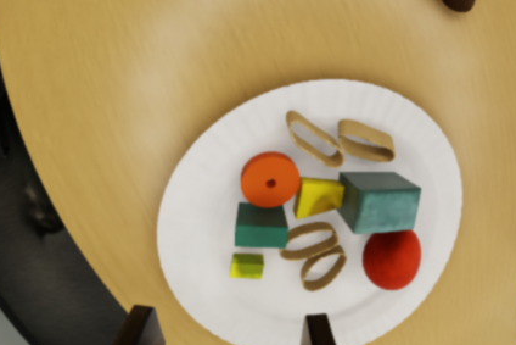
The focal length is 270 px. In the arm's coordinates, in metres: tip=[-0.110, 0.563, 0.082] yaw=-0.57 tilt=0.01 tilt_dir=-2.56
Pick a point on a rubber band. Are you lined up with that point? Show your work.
Rubber band: pixel (365, 129)
Spot straight below the gripper: (241, 231)
Offset right in the image ≈ 0.073 m
Offset up in the image ≈ 0.053 m
Image right, in the arm's axes = (cos(yaw), sin(yaw)) = (cos(-0.57), sin(-0.57)) = (0.842, -0.540)
Image up, in the arm's axes = (-sin(yaw), cos(yaw)) = (0.540, 0.842)
Move = offset right × image right + offset up × image up = 0.073 × (0.842, -0.540) + 0.053 × (0.540, 0.842) = (0.090, 0.005) m
Target = tip + move = (-0.110, 0.563) + (0.090, 0.005) = (-0.020, 0.568) m
Distance to move = √(0.090² + 0.005²) = 0.090 m
Lined up (within 0.02 m)? 0.090 ≥ 0.02, so no
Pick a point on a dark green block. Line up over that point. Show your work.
Dark green block: pixel (268, 233)
Spot straight below the gripper: (241, 231)
Offset right in the image ≈ 0.015 m
Offset up in the image ≈ -0.001 m
Image right, in the arm's axes = (cos(yaw), sin(yaw)) = (cos(-0.57), sin(-0.57)) = (0.842, -0.540)
Image up, in the arm's axes = (-sin(yaw), cos(yaw)) = (0.540, 0.842)
Move = offset right × image right + offset up × image up = 0.015 × (0.842, -0.540) + (-0.001) × (0.540, 0.842) = (0.012, -0.009) m
Target = tip + move = (-0.110, 0.563) + (0.012, -0.009) = (-0.098, 0.554) m
Distance to move = √(0.012² + (-0.009)²) = 0.015 m
Lined up before moving (within 0.02 m)? 0.015 < 0.02, so yes
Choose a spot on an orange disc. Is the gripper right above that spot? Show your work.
Orange disc: pixel (257, 174)
Spot straight below the gripper: (241, 231)
Offset right in the image ≈ 0.008 m
Offset up in the image ≈ 0.026 m
Image right, in the arm's axes = (cos(yaw), sin(yaw)) = (cos(-0.57), sin(-0.57)) = (0.842, -0.540)
Image up, in the arm's axes = (-sin(yaw), cos(yaw)) = (0.540, 0.842)
Move = offset right × image right + offset up × image up = 0.008 × (0.842, -0.540) + 0.026 × (0.540, 0.842) = (0.021, 0.018) m
Target = tip + move = (-0.110, 0.563) + (0.021, 0.018) = (-0.089, 0.581) m
Distance to move = √(0.021² + 0.018²) = 0.028 m
Lined up (within 0.02 m)? 0.028 ≥ 0.02, so no
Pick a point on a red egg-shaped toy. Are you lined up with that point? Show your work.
Red egg-shaped toy: pixel (385, 250)
Spot straight below the gripper: (241, 231)
Offset right in the image ≈ 0.086 m
Offset up in the image ≈ -0.018 m
Image right, in the arm's axes = (cos(yaw), sin(yaw)) = (cos(-0.57), sin(-0.57)) = (0.842, -0.540)
Image up, in the arm's axes = (-sin(yaw), cos(yaw)) = (0.540, 0.842)
Move = offset right × image right + offset up × image up = 0.086 × (0.842, -0.540) + (-0.018) × (0.540, 0.842) = (0.063, -0.062) m
Target = tip + move = (-0.110, 0.563) + (0.063, -0.062) = (-0.047, 0.501) m
Distance to move = √(0.063² + (-0.062)²) = 0.088 m
Lined up (within 0.02 m)? 0.088 ≥ 0.02, so no
